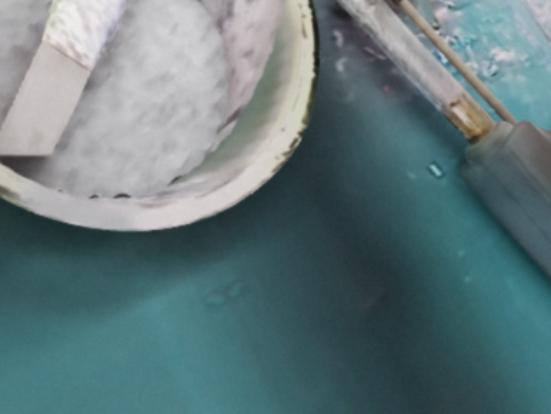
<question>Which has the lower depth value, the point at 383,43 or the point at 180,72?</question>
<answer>the point at 180,72</answer>
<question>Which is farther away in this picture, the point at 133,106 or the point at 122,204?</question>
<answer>the point at 133,106</answer>
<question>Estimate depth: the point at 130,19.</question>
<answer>roughly 23.4 cm</answer>
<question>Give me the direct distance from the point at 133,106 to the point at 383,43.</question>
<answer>roughly 10.9 cm</answer>
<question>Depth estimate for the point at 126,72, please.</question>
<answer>roughly 22.4 cm</answer>
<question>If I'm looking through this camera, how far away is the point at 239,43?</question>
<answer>roughly 24.4 cm</answer>
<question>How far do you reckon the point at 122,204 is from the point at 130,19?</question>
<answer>roughly 8.6 cm</answer>
